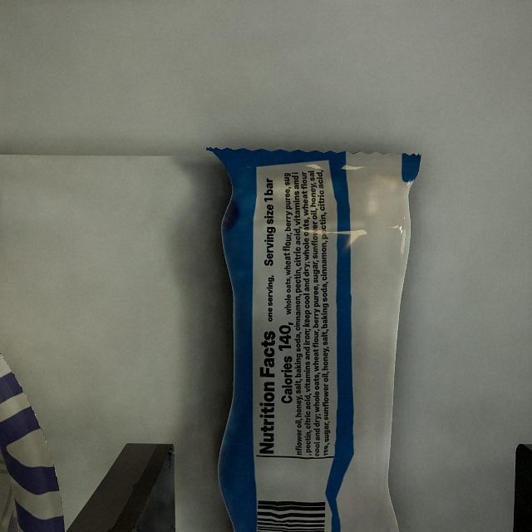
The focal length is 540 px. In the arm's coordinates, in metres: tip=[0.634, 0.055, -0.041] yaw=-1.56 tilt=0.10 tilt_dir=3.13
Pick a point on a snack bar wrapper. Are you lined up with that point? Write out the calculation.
Snack bar wrapper: pixel (305, 322)
Where the gripper would land: (318, 396)
Gap right in the image ≈ -0.004 m
Gap up in the image ≈ 0.019 m
Image right, in the arm's axes = (cos(yaw), sin(yaw)) = (cos(-1.56), sin(-1.56)) = (0.011, -1.000)
Image up, in the arm's axes = (-sin(yaw), cos(yaw)) = (1.000, 0.011)
Move = gap right × image right + gap up × image up = -0.004 × (0.011, -1.000) + 0.019 × (1.000, 0.011) = (0.019, 0.004) m
New position = tip + move = (0.634, 0.055) + (0.019, 0.004) = (0.653, 0.059) m
Distance to move = √(0.019² + 0.004²) = 0.019 m
Lined up (within 0.02 m)? 0.019 < 0.02, so yes
